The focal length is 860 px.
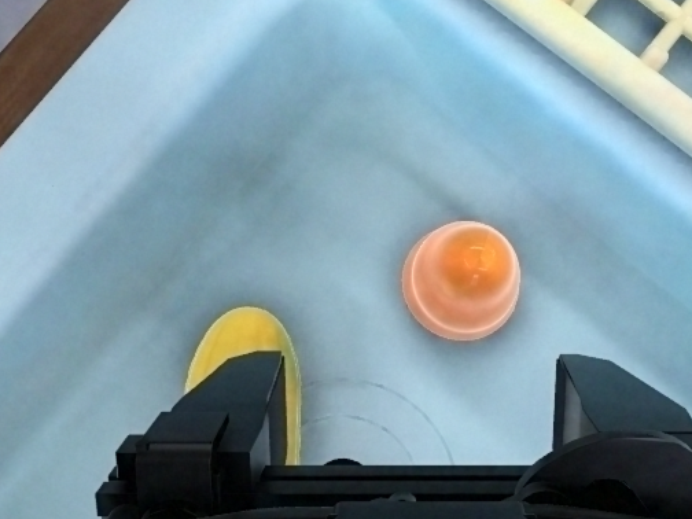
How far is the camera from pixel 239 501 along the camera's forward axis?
0.425 ft

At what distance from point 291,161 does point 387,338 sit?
0.188 ft

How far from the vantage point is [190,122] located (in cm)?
19.4

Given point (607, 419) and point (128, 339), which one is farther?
point (128, 339)

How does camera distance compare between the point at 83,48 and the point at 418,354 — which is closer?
the point at 418,354

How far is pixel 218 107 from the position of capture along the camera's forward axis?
0.657 feet

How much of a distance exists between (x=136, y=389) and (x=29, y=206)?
0.071 metres

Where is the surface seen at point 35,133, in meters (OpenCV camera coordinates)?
(-0.067, -0.027, 0.192)

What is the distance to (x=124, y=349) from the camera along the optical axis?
0.241m

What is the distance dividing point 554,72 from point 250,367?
0.303ft

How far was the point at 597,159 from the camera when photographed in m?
0.191

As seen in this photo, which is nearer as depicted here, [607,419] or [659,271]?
[607,419]

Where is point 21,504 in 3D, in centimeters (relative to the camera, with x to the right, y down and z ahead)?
(-8.9, 6.7, 23.8)

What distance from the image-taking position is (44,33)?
0.969 ft

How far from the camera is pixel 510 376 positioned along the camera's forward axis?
236 mm

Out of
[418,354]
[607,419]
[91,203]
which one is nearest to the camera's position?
[607,419]

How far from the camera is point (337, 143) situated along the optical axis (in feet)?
0.812

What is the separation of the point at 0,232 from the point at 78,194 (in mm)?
18

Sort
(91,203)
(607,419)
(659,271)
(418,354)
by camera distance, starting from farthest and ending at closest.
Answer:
(418,354) > (659,271) > (91,203) > (607,419)

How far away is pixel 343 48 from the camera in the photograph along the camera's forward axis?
22.5 cm

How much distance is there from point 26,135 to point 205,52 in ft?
0.140

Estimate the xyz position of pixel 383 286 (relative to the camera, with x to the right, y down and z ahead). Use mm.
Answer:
(11, 8, 241)
